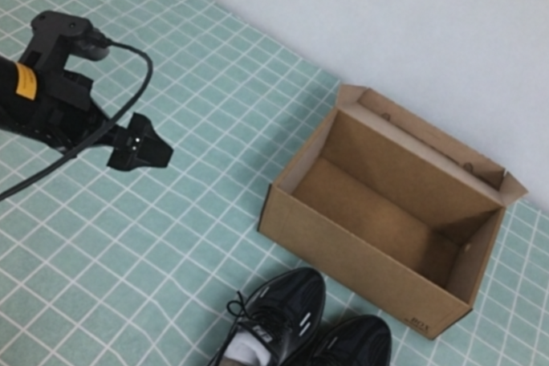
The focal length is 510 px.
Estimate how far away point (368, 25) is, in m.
1.019
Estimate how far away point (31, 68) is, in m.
0.447
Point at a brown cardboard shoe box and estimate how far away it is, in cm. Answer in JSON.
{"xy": [383, 229], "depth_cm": 88.4}
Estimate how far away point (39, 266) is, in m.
0.689
